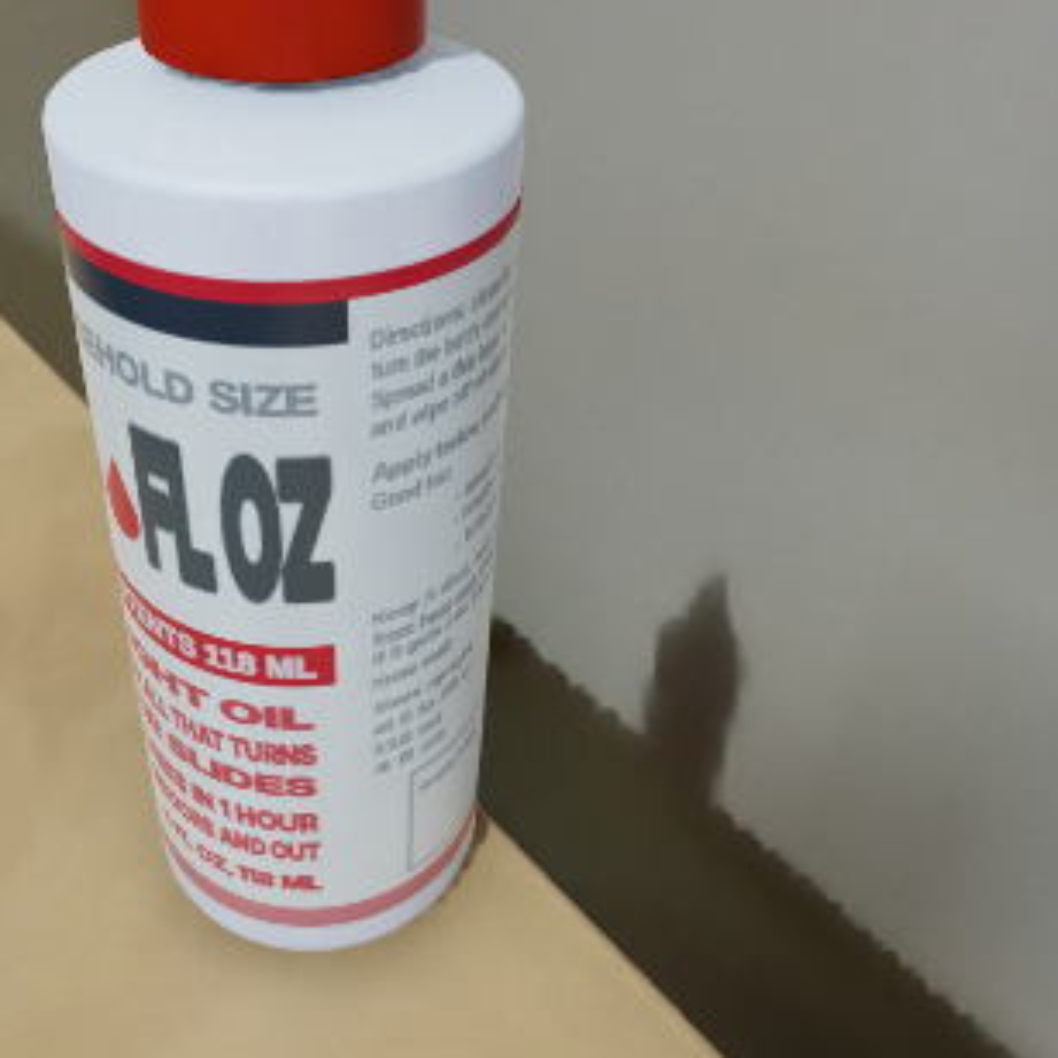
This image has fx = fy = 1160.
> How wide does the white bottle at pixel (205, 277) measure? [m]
0.038m
